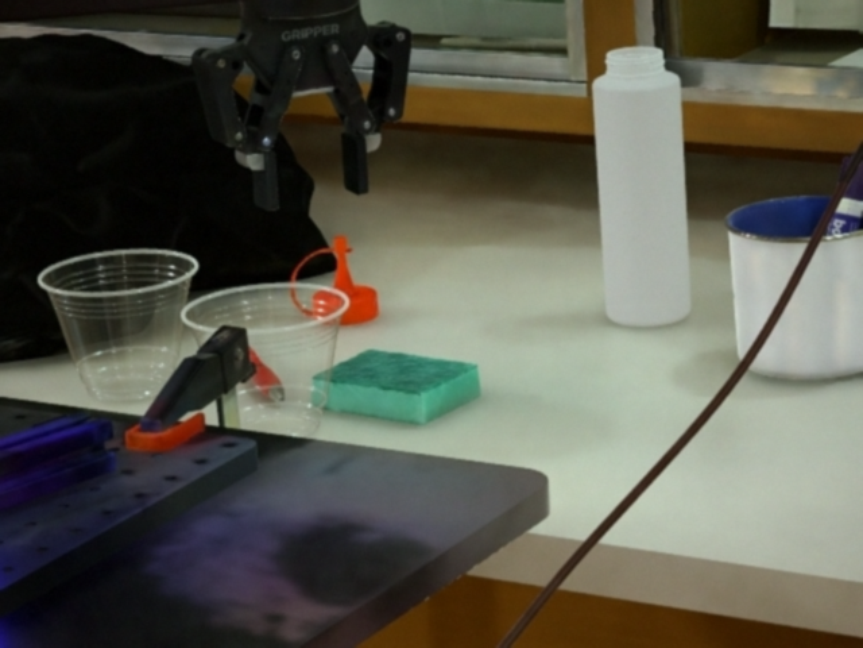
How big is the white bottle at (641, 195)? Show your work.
Physical size ≈ 17.1 cm
Edge pixels: (634, 47), (648, 326)
Size in the image = √((648 - 634)² + (326 - 47)²) = 279 px
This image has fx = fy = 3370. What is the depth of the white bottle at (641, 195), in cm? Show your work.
Distance from the camera = focal length × physical size / size in the image = 3370 × 17.1 / 279 = 206.5 cm
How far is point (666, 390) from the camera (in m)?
1.955
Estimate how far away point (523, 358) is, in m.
2.035
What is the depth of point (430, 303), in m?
2.165
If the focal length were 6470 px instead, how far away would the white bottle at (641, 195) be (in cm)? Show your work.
Distance from the camera = focal length × physical size / size in the image = 6470 × 17.1 / 279 = 396.5 cm
